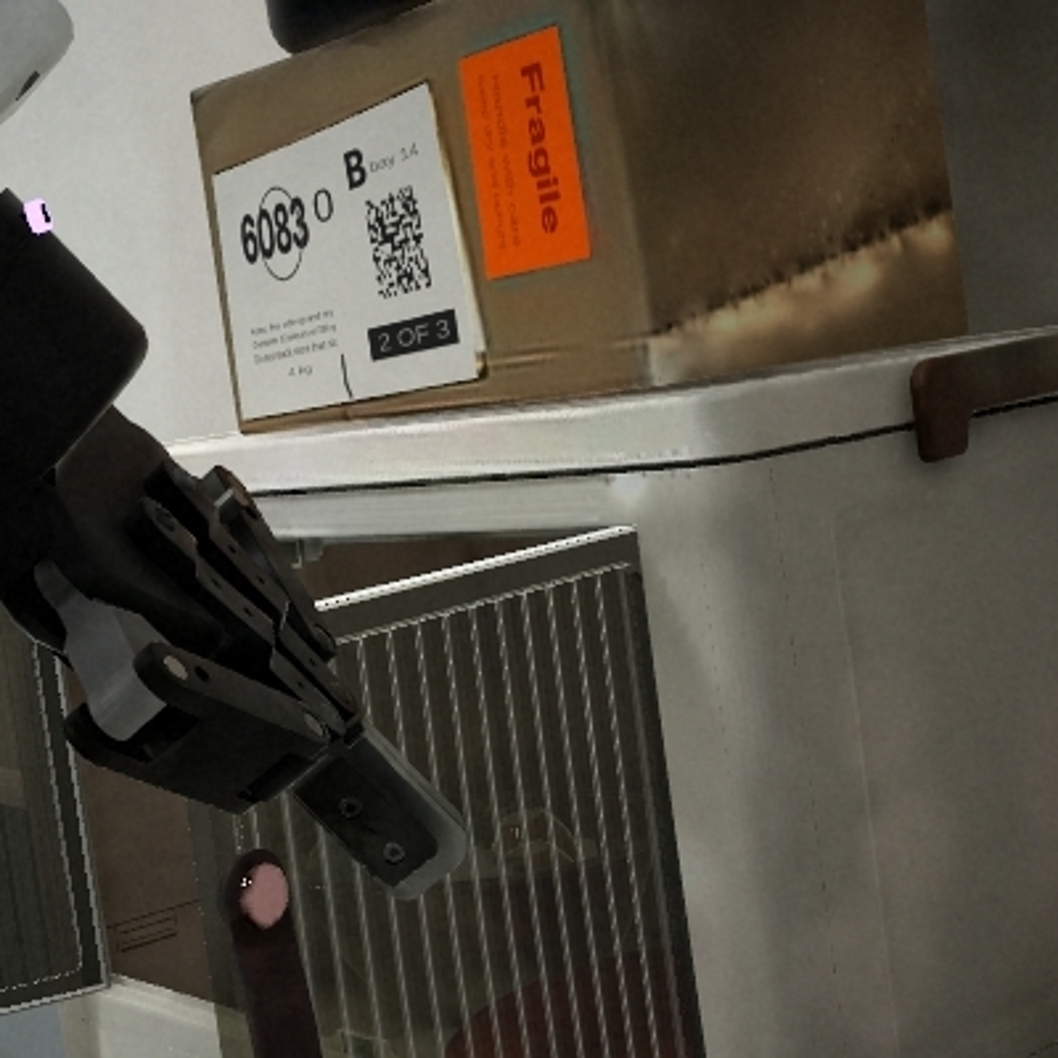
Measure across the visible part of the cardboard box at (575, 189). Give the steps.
True size ≈ 29.9 cm
Endpoints: (210, 235), (943, 143)
Apparent size = √((943 − 210)² + (235 − 143)²) = 739 px
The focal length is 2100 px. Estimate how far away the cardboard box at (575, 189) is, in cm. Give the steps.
Depth = focal length × true size ÷ apparent size = 2100 × 29.9 ÷ 739 = 85.0 cm
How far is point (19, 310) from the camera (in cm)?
40.9
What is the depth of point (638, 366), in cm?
72.6
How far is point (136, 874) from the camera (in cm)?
101.6
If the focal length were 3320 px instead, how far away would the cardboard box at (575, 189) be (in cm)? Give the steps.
Depth = focal length × true size ÷ apparent size = 3320 × 29.9 ÷ 739 = 134.3 cm
